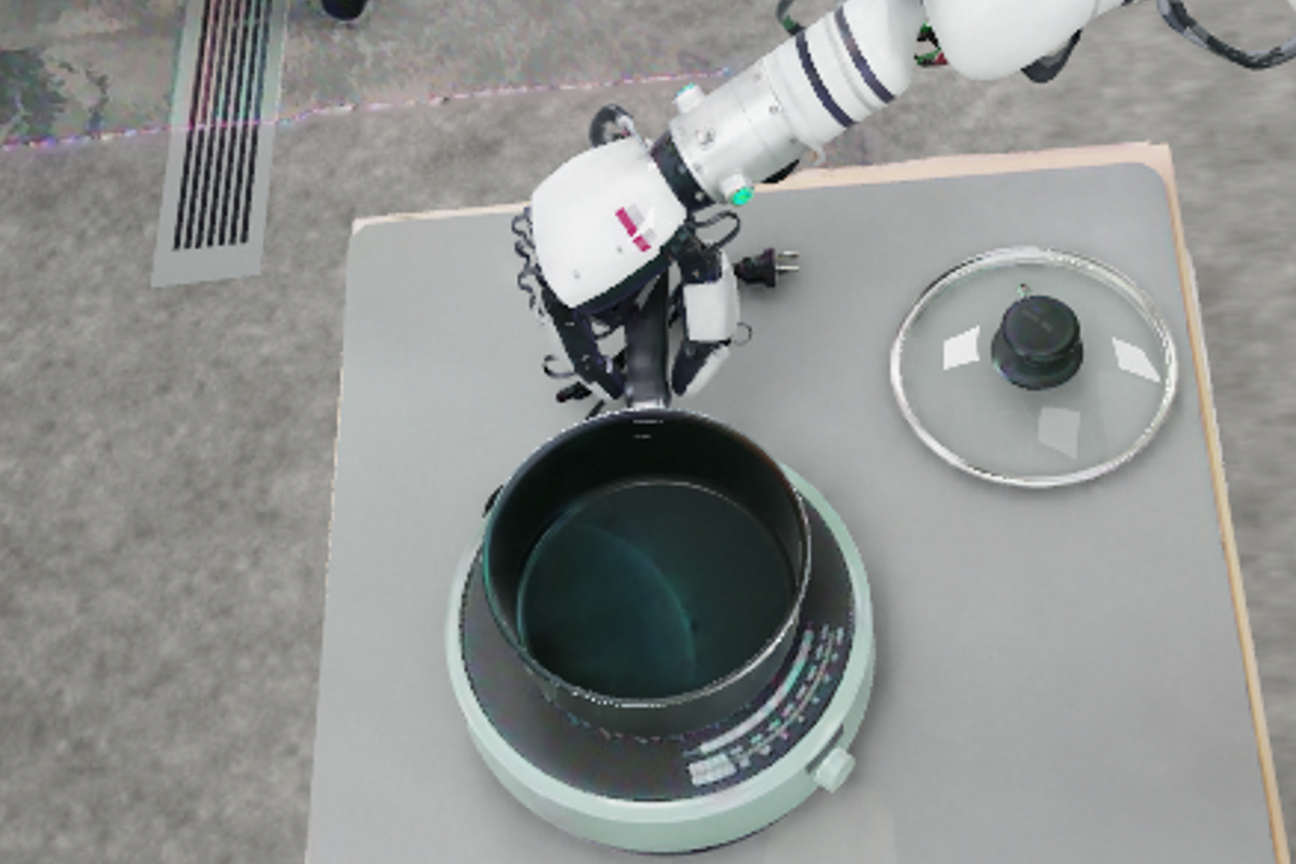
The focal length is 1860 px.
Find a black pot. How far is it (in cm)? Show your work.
Pixel: (584, 563)
Edges: (491, 615), (766, 452)
Size in pixels = √((766 - 491)² + (615 - 452)²) = 320 px
True size ≈ 19.1 cm
Distance = focal length · true size / size in pixels = 1860 · 19.1 / 320 = 111.0 cm
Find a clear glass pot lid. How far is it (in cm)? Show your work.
Pixel: (1022, 409)
Edges: (890, 365), (1177, 365)
Size in pixels = 1177 - 890 = 287 px
True size ≈ 19.2 cm
Distance = focal length · true size / size in pixels = 1860 · 19.2 / 287 = 124.4 cm
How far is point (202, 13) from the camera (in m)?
2.627
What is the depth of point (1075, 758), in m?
1.157
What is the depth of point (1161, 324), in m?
1.276
